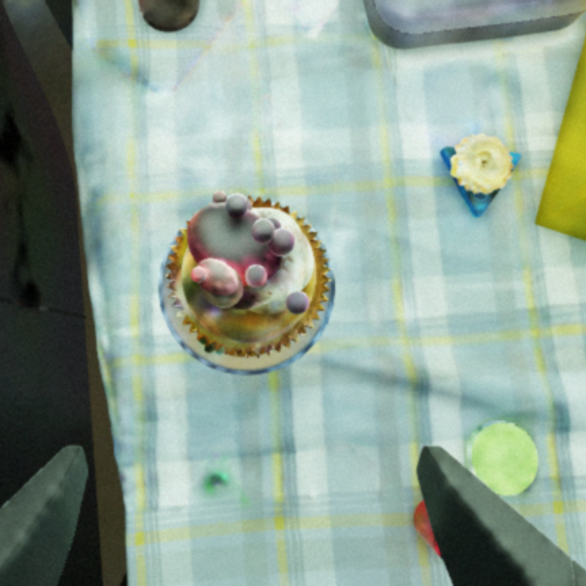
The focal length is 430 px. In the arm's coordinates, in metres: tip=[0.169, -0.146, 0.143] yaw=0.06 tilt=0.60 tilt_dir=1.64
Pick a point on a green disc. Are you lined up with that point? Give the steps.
Green disc: at (509, 474)
Spot straight below the gripper: (242, 388)
Error right in the picture ≈ 0.168 m
Error up in the picture ≈ -0.053 m
Picture right, in the arm's axes = (cos(yaw), sin(yaw)) = (cos(0.06), sin(0.06)) = (0.998, 0.060)
Picture up, in the arm's axes = (-sin(yaw), cos(yaw)) = (-0.060, 0.998)
Move = error right * picture right + error up * picture up = 0.168 * (0.998, 0.060) + (-0.053) * (-0.060, 0.998) = (0.171, -0.043) m
Goal = tip + move = (0.169, -0.146) + (0.171, -0.043) = (0.340, -0.189) m
Length of the move = sqrt(0.171^2 + (-0.043)^2) = 0.176 m
Lined up (within 0.02 m)? 0.176 >= 0.02, so no
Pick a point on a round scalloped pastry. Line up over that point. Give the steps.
Round scalloped pastry: at (476, 163)
Spot straight below the gripper: (242, 388)
Error right in the picture ≈ 0.156 m
Error up in the picture ≈ 0.148 m
Picture right, in the arm's axes = (cos(yaw), sin(yaw)) = (cos(0.06), sin(0.06)) = (0.998, 0.060)
Picture up, in the arm's axes = (-sin(yaw), cos(yaw)) = (-0.060, 0.998)
Move = error right * picture right + error up * picture up = 0.156 * (0.998, 0.060) + 0.148 * (-0.060, 0.998) = (0.147, 0.157) m
Goal = tip + move = (0.169, -0.146) + (0.147, 0.157) = (0.316, 0.011) m
Length of the move = sqrt(0.147^2 + 0.157^2) = 0.215 m
Lined up before moving (within 0.02 m)? 0.215 >= 0.02, so no
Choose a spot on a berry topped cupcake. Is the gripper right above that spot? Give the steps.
Berry topped cupcake: at (250, 288)
Spot straight below the gripper: (242, 388)
Error right in the picture ≈ 0.001 m
Error up in the picture ≈ 0.050 m
Picture right, in the arm's axes = (cos(yaw), sin(yaw)) = (cos(0.06), sin(0.06)) = (0.998, 0.060)
Picture up, in the arm's axes = (-sin(yaw), cos(yaw)) = (-0.060, 0.998)
Move = error right * picture right + error up * picture up = 0.001 * (0.998, 0.060) + 0.050 * (-0.060, 0.998) = (-0.002, 0.050) m
Goal = tip + move = (0.169, -0.146) + (-0.002, 0.050) = (0.167, -0.096) m
Length of the move = sqrt((-0.002)^2 + 0.050^2) = 0.050 m
Lined up (within 0.02 m)? 0.050 >= 0.02, so no
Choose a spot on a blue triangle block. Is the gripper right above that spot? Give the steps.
Blue triangle block: at (474, 208)
Spot straight below the gripper: (242, 388)
Error right in the picture ≈ 0.156 m
Error up in the picture ≈ 0.120 m
Picture right, in the arm's axes = (cos(yaw), sin(yaw)) = (cos(0.06), sin(0.06)) = (0.998, 0.060)
Picture up, in the arm's axes = (-sin(yaw), cos(yaw)) = (-0.060, 0.998)
Move = error right * picture right + error up * picture up = 0.156 * (0.998, 0.060) + 0.120 * (-0.060, 0.998) = (0.148, 0.129) m
Goal = tip + move = (0.169, -0.146) + (0.148, 0.129) = (0.317, -0.017) m
Length of the move = sqrt(0.148^2 + 0.129^2) = 0.196 m
Lined up (within 0.02 m)? 0.196 >= 0.02, so no
